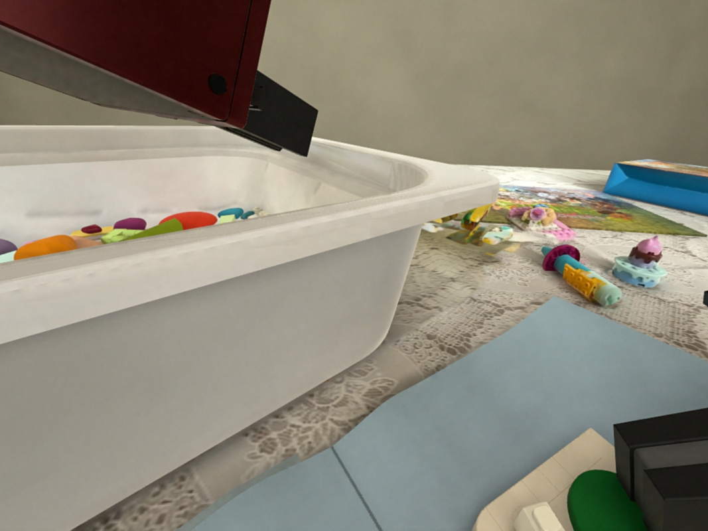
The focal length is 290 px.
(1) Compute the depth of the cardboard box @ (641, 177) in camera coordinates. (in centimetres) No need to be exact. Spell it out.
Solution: forty-seven centimetres
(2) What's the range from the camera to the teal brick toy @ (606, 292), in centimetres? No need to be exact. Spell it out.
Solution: twenty centimetres
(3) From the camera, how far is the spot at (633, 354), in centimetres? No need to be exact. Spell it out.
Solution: sixteen centimetres
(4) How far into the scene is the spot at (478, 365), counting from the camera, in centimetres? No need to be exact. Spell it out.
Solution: fifteen centimetres
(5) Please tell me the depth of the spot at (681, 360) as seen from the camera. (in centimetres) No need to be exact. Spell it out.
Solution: fifteen centimetres
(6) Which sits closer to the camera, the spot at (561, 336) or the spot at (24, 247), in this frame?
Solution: the spot at (561, 336)
